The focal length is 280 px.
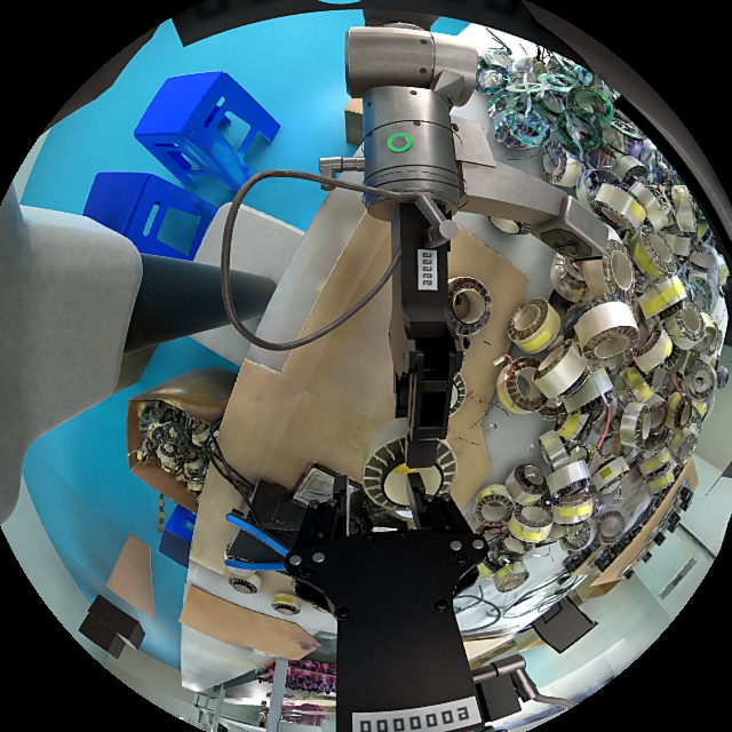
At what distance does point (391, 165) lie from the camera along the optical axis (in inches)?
4.57

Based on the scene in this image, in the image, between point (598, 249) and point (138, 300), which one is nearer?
point (598, 249)

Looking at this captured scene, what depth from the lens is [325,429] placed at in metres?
0.353

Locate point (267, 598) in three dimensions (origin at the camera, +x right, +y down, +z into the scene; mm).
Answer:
(-240, 564, 467)

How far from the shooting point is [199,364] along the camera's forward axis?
42.42 inches

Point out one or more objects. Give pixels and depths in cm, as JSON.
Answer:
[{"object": "heap stator", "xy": [572, 159], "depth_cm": 21.1}]

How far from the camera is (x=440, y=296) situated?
0.448ft

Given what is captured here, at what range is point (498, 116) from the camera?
22.2 centimetres

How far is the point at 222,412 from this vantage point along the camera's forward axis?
78.8cm

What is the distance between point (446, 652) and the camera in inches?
2.02

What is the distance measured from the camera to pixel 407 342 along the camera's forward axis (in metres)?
0.122

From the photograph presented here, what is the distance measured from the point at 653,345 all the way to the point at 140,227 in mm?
1149

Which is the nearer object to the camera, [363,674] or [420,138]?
[363,674]

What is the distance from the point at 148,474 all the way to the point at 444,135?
1.253 meters

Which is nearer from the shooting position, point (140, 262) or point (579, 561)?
point (140, 262)

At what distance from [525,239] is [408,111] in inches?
10.97

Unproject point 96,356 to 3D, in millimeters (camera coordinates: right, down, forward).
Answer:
(-238, -9, 160)

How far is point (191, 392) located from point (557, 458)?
0.973 meters
